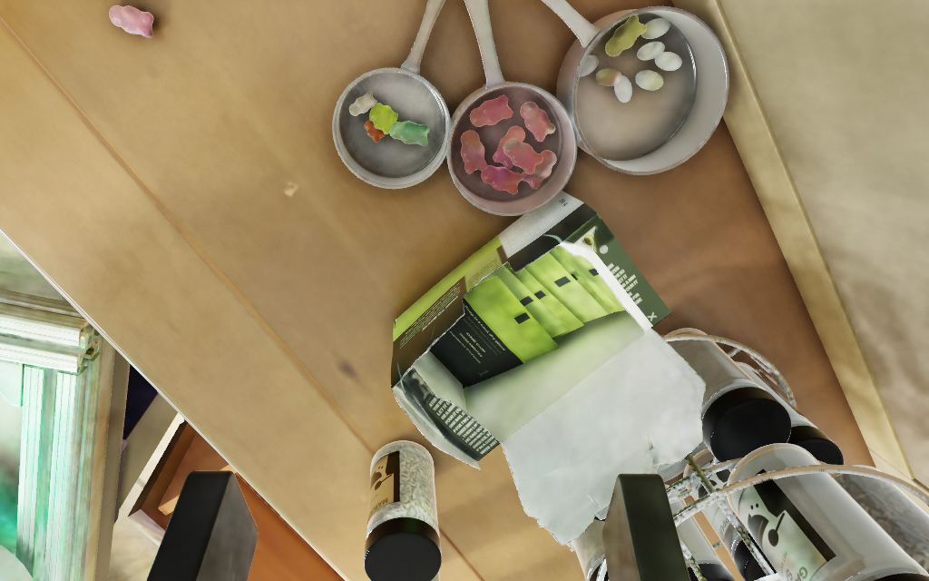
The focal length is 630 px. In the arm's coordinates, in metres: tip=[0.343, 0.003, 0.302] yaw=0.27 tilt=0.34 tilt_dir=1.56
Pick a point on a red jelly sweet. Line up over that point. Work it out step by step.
Red jelly sweet: at (501, 181)
Where the gripper would land: (408, 185)
Offset right in the picture ≈ 0.054 m
Offset up in the picture ≈ -0.001 m
Picture right, in the arm's axes = (cos(yaw), sin(yaw)) = (cos(0.27), sin(0.27)) = (0.964, 0.267)
Picture up, in the arm's axes = (-sin(yaw), cos(yaw)) = (-0.267, 0.964)
Move = offset right * picture right + offset up * picture up = 0.054 * (0.964, 0.267) + (-0.001) * (-0.267, 0.964) = (0.052, 0.013) m
New position = tip + move = (0.343, 0.003) + (0.052, 0.013) = (0.395, 0.016) m
Length of the move = sqrt(0.052^2 + 0.013^2) = 0.054 m
Lined up before the move (within 0.02 m)? 0.054 >= 0.02, so no
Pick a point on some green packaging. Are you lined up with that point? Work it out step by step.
Green packaging: at (576, 276)
Where the gripper would land: (408, 185)
Offset right in the picture ≈ 0.091 m
Offset up in the picture ≈ -0.048 m
Picture right, in the arm's axes = (cos(yaw), sin(yaw)) = (cos(0.27), sin(0.27)) = (0.964, 0.267)
Picture up, in the arm's axes = (-sin(yaw), cos(yaw)) = (-0.267, 0.964)
Move = offset right * picture right + offset up * picture up = 0.091 * (0.964, 0.267) + (-0.048) * (-0.267, 0.964) = (0.101, -0.022) m
New position = tip + move = (0.343, 0.003) + (0.101, -0.022) = (0.444, -0.019) m
Length of the move = sqrt(0.101^2 + (-0.022)^2) = 0.103 m
Lined up (within 0.02 m)? 0.103 >= 0.02, so no
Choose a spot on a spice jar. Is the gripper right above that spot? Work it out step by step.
Spice jar: at (403, 471)
Where the gripper would land: (408, 185)
Offset right in the picture ≈ -0.009 m
Offset up in the picture ≈ -0.181 m
Picture right, in the arm's axes = (cos(yaw), sin(yaw)) = (cos(0.27), sin(0.27)) = (0.964, 0.267)
Picture up, in the arm's axes = (-sin(yaw), cos(yaw)) = (-0.267, 0.964)
Move = offset right * picture right + offset up * picture up = -0.009 * (0.964, 0.267) + (-0.181) * (-0.267, 0.964) = (0.040, -0.177) m
New position = tip + move = (0.343, 0.003) + (0.040, -0.177) = (0.383, -0.174) m
Length of the move = sqrt(0.040^2 + (-0.177)^2) = 0.181 m
Lined up (within 0.02 m)? 0.181 >= 0.02, so no
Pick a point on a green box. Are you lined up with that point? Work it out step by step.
Green box: at (648, 387)
Where the gripper would land: (408, 185)
Offset right in the picture ≈ 0.111 m
Offset up in the picture ≈ -0.080 m
Picture right, in the arm's axes = (cos(yaw), sin(yaw)) = (cos(0.27), sin(0.27)) = (0.964, 0.267)
Picture up, in the arm's axes = (-sin(yaw), cos(yaw)) = (-0.267, 0.964)
Move = offset right * picture right + offset up * picture up = 0.111 * (0.964, 0.267) + (-0.080) * (-0.267, 0.964) = (0.128, -0.047) m
New position = tip + move = (0.343, 0.003) + (0.128, -0.047) = (0.471, -0.044) m
Length of the move = sqrt(0.128^2 + (-0.047)^2) = 0.136 m
Lined up (within 0.02 m)? 0.136 >= 0.02, so no
